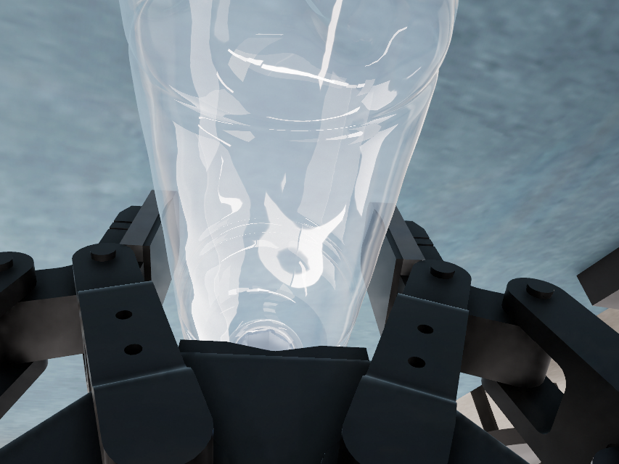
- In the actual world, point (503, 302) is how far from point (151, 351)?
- 7.2 centimeters
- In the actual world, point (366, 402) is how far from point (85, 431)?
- 3.6 centimeters
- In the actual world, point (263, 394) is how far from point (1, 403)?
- 5.5 centimeters
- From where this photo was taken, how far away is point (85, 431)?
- 6.9 centimeters
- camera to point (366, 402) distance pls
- 6.7 centimeters
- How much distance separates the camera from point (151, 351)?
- 7.5 centimeters
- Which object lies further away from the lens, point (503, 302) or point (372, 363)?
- point (503, 302)
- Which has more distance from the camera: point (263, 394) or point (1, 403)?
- point (1, 403)
